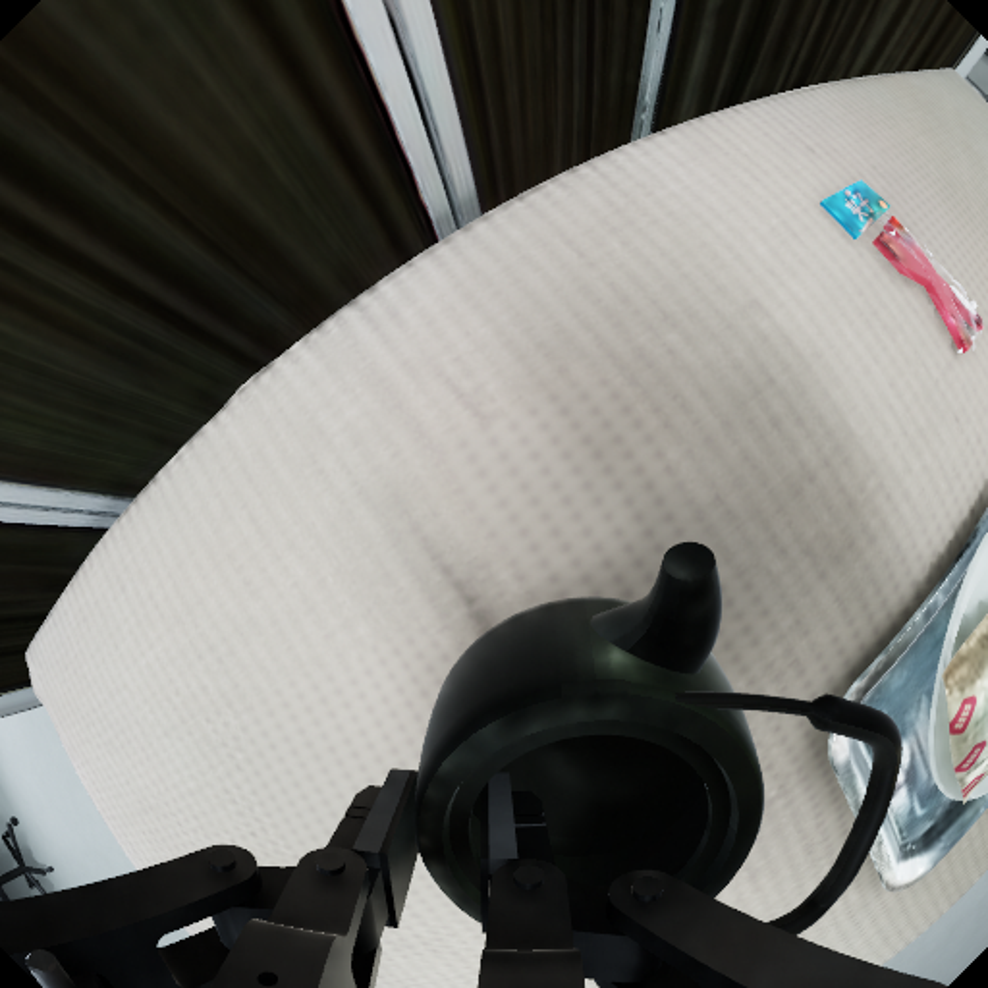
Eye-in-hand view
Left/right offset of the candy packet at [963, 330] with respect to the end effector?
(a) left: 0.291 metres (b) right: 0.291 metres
b
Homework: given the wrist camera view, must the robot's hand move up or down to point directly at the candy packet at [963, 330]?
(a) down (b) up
b
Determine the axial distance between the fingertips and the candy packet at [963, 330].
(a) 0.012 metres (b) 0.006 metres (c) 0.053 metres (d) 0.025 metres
c
